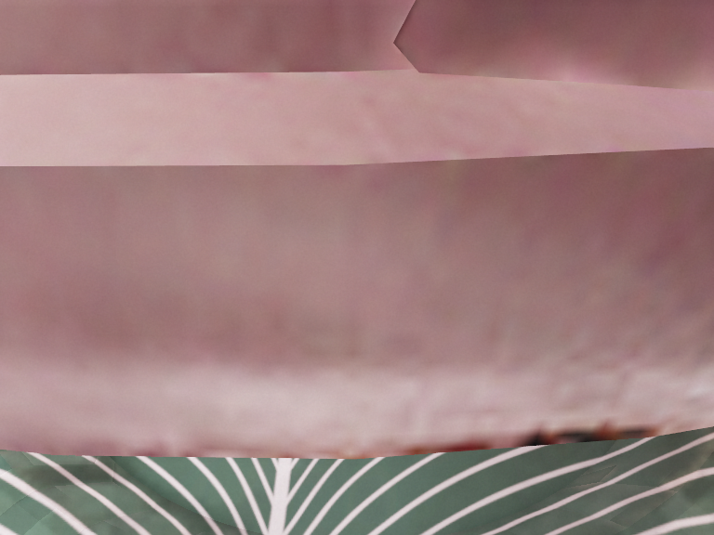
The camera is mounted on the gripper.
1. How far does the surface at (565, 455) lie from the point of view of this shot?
Approximately 6.3in.
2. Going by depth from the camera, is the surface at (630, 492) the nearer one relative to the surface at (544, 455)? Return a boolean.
True
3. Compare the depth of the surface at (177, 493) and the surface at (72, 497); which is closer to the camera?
The surface at (72, 497).
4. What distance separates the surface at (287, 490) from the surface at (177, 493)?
Approximately 1.2in.
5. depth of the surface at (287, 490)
Approximately 5.9in.
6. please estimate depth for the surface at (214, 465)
Approximately 6.2in.
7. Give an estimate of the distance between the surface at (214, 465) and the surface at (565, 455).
Approximately 4.0in.
